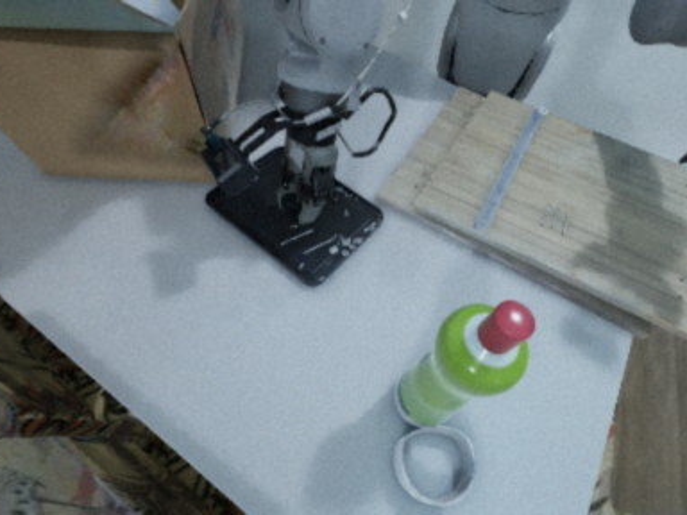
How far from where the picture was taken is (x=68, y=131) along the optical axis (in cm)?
49.9

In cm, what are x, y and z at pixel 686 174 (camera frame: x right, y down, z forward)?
(61.5, -14.9, 60.0)

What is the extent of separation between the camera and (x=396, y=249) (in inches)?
21.04

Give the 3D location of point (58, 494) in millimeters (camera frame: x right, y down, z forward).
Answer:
(-293, 246, 406)

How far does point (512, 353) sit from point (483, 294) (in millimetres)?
270

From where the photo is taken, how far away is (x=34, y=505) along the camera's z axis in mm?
370

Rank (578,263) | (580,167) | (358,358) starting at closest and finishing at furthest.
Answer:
(358,358) < (578,263) < (580,167)

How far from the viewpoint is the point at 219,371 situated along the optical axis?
434mm

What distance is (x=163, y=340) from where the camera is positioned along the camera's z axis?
450 mm

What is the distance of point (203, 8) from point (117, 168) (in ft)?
0.827

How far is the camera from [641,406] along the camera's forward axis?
2.110ft

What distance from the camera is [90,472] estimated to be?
47.3 centimetres

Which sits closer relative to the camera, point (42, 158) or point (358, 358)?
point (358, 358)

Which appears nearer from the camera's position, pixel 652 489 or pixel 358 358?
pixel 358 358

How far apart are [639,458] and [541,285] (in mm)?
401

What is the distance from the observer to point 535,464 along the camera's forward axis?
0.392m

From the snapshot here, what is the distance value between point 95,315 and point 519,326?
0.474 metres
